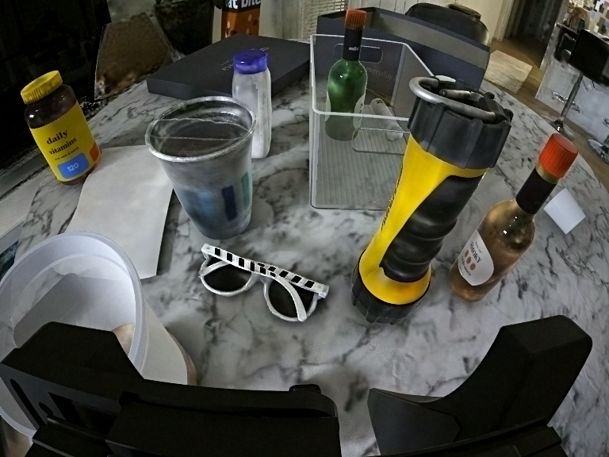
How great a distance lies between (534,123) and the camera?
542 millimetres

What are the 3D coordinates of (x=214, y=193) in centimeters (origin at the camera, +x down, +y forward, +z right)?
(-2.9, 25.5, -7.6)

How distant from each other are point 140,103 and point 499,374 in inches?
25.44

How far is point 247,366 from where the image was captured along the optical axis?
239mm

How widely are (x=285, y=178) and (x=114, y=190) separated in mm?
230

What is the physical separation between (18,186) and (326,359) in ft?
2.836

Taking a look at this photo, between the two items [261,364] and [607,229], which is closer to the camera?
[261,364]

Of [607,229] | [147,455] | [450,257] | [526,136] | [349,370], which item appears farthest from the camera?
[526,136]

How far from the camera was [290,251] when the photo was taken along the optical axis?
31.3 cm

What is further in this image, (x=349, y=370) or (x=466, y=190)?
(x=349, y=370)

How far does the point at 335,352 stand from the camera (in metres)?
0.249

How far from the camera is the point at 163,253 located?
305 millimetres

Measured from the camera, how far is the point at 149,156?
0.403 m

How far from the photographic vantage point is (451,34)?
0.581m

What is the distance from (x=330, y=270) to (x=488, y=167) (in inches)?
7.62

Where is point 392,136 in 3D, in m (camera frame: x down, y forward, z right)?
(-0.132, 0.425, 0.128)

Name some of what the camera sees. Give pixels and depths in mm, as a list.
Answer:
- white framed sunglasses [289,286]: 264 mm
- yellow capped jar [59,144]: 312 mm
- cup [212,200]: 261 mm
- red capped bottle [511,238]: 206 mm

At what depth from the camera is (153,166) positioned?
0.390m
